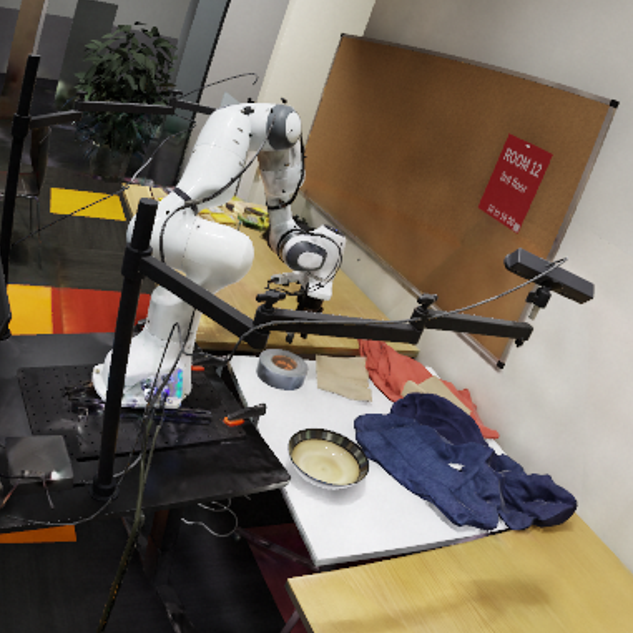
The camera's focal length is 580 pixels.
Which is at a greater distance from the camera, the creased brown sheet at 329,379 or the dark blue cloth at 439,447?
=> The creased brown sheet.
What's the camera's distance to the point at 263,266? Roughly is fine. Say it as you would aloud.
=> Eight feet.
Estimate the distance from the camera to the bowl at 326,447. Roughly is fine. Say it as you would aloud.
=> Five feet.
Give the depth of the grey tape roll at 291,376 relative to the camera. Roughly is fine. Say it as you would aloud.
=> Five feet.
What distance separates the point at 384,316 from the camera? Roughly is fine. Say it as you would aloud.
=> Eight feet.
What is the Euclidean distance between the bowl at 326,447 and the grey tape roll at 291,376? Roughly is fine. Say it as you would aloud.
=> One foot.
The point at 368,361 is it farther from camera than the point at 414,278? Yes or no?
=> No.
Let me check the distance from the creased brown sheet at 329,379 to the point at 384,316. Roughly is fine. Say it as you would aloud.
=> Two feet.
